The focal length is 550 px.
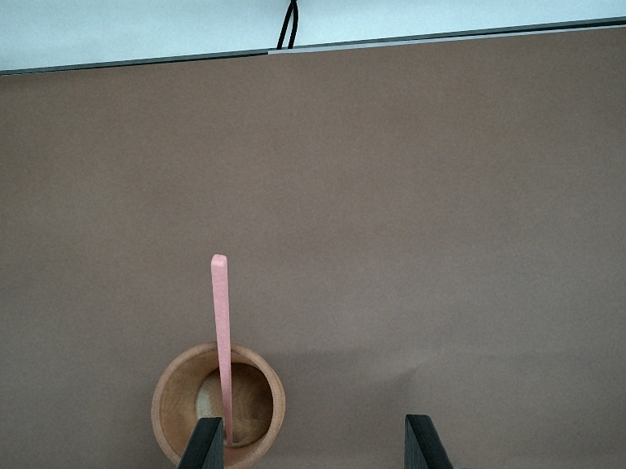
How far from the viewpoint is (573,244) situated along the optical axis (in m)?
0.512

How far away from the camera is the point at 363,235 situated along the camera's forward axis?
0.507 m

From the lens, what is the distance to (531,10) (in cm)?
59.8

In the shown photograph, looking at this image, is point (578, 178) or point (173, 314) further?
point (578, 178)

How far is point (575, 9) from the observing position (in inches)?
23.65

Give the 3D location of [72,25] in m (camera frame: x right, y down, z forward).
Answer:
(-0.248, -0.216, 0.573)

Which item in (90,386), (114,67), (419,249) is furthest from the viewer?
(114,67)

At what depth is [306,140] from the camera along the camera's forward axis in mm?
532

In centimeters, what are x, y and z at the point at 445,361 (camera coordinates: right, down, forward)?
(11.4, 11.0, 47.8)

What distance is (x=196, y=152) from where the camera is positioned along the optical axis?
525 millimetres

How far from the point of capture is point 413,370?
18.70 inches

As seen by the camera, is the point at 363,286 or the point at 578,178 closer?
the point at 363,286

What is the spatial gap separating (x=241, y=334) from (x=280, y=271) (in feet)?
0.212

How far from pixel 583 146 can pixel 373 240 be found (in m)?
0.230

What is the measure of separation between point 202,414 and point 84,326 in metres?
0.128

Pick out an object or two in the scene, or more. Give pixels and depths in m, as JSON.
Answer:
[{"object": "pink chopstick", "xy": [224, 357], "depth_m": 0.343}]

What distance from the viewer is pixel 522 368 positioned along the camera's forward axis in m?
0.479

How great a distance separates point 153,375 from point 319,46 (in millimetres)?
365
